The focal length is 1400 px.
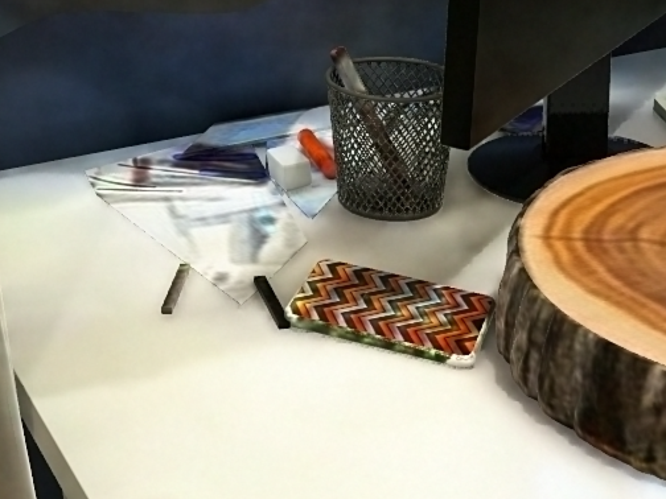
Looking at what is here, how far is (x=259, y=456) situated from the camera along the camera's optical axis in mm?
780

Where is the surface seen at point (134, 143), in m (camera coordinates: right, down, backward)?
(-0.168, -0.090, -1.188)

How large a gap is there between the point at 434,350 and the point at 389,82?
0.47m

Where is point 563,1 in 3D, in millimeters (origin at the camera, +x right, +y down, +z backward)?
(156, -167, -946)

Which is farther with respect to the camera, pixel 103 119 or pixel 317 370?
pixel 103 119

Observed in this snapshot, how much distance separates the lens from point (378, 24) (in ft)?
4.11

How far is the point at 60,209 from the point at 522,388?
0.41 m

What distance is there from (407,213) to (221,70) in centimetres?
24.9

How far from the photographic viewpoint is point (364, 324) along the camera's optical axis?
89.3cm

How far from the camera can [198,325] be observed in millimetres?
911

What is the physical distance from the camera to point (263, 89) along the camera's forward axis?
1224 millimetres

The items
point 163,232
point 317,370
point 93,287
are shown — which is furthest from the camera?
point 163,232

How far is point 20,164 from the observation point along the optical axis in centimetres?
114.8

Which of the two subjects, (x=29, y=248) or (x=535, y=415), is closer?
(x=535, y=415)

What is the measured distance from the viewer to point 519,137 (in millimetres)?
1167

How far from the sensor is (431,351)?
86.5cm

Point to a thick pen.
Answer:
(352,85)

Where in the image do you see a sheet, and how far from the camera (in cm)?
(176, 193), 109.1 cm

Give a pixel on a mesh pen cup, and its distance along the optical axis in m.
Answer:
(378, 189), 1.037 m

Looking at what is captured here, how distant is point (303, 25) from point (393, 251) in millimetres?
297
